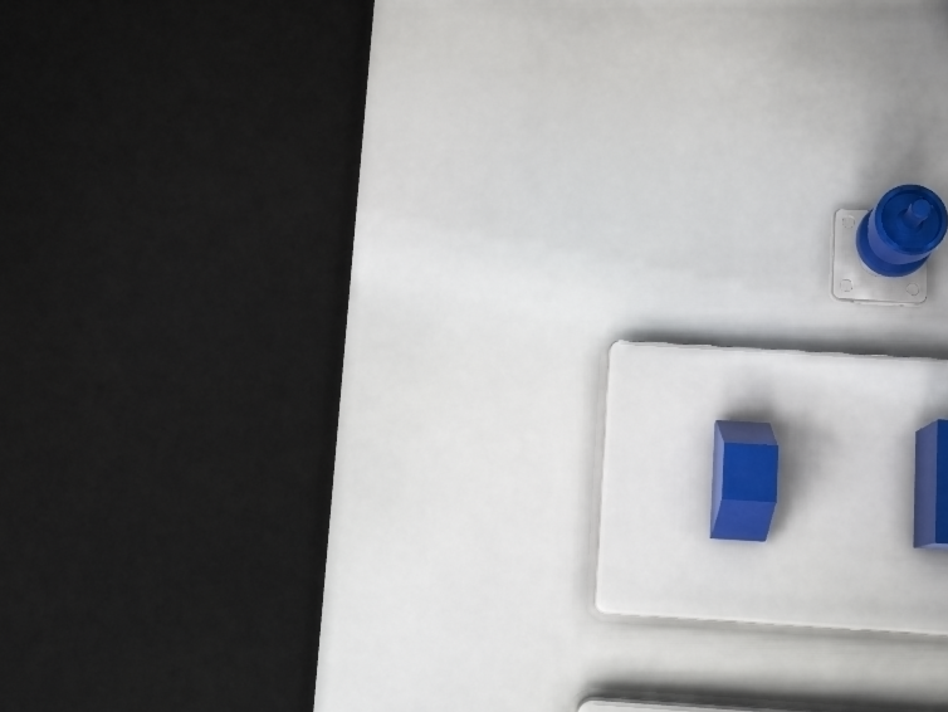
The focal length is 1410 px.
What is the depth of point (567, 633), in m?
0.260
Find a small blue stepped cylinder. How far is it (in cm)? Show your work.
Location: (903, 228)
Edges: (867, 265), (937, 195)
Size in the image = √((937 - 867)² + (265 - 195)²) = 99 px
Actual size ≈ 1.8 cm
Distance = focal length · actual size / size in the image = 1410 · 1.8 / 99 = 25.6 cm
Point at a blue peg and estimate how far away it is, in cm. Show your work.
Location: (746, 464)
Edges: (742, 540), (747, 421)
Size in the image = √((747 - 742)² + (540 - 421)²) = 119 px
Actual size ≈ 2.1 cm
Distance = focal length · actual size / size in the image = 1410 · 2.1 / 119 = 24.9 cm
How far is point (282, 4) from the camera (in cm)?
28.9
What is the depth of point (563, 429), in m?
0.265
